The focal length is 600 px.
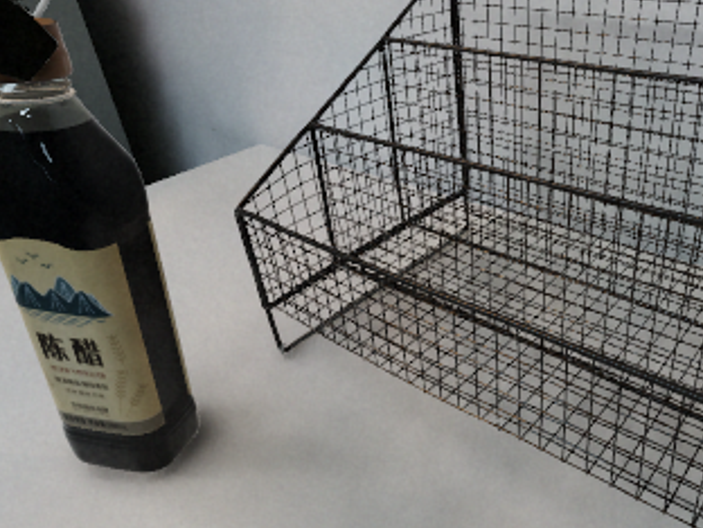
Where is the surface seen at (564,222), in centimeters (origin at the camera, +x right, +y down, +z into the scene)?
(21.1, -4.1, 55.4)

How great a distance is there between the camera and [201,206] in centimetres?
72.4

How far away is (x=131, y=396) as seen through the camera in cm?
36.0

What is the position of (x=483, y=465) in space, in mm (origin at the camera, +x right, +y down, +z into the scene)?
(80, 117, 342)

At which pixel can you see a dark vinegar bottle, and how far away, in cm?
(50,150), 30.2 cm

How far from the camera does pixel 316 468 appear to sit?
0.370 m

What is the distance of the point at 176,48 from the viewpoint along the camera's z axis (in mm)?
925

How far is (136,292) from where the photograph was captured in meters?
0.345

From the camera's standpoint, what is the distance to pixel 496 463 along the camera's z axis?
341mm

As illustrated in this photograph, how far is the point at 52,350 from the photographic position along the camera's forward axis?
359 millimetres

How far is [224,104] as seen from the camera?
2.967ft
